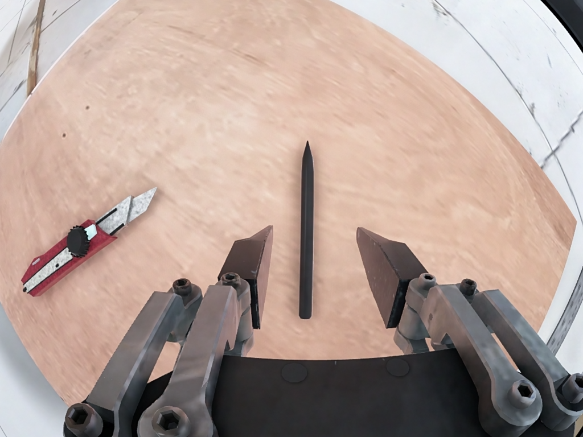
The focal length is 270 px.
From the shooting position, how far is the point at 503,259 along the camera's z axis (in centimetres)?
18.1

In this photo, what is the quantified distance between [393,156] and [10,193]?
413mm

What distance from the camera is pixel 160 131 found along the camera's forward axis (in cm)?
19.7

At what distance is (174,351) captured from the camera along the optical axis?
0.173 metres

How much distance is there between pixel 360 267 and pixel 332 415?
0.153 metres

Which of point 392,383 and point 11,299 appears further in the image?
point 11,299

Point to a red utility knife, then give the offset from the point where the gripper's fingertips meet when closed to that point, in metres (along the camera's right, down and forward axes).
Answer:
[82, 236], offset (-0.175, 0.007, 0.030)

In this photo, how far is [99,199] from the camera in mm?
189

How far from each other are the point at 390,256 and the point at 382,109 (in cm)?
15.5

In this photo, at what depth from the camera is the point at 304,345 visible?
0.174 meters

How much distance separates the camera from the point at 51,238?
184 mm

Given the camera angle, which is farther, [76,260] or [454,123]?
[454,123]

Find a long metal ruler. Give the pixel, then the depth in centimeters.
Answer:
(557,342), 17.0 centimeters

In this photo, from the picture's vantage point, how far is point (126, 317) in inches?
6.92

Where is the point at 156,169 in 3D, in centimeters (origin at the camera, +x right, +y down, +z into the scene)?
(-10.7, -3.9, 19.2)

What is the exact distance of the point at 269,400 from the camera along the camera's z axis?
37 millimetres

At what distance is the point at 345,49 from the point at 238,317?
238 mm

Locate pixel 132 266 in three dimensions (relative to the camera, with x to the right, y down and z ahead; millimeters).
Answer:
(-124, 37, 182)

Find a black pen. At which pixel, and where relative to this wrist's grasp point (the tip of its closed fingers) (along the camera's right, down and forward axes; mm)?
(307, 219), offset (-2, -6, 42)
